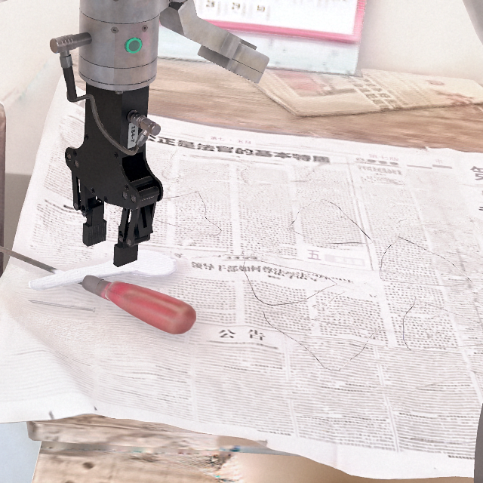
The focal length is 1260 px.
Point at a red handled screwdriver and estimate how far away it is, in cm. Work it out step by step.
Location: (151, 306)
Opposite edges: (131, 315), (143, 286)
Apparent size = sqrt((143 - 131)^2 + (315 - 286)^2) = 31 px
Actual size: about 2.3 cm
Distance = focal length * actual size / apparent size = 1260 * 2.3 / 31 = 93.5 cm
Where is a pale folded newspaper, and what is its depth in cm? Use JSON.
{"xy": [324, 99], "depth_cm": 141.2}
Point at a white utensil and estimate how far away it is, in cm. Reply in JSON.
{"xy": [156, 262], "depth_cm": 103.3}
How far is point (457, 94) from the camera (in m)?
1.48
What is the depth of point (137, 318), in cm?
95.9
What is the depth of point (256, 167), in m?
1.24
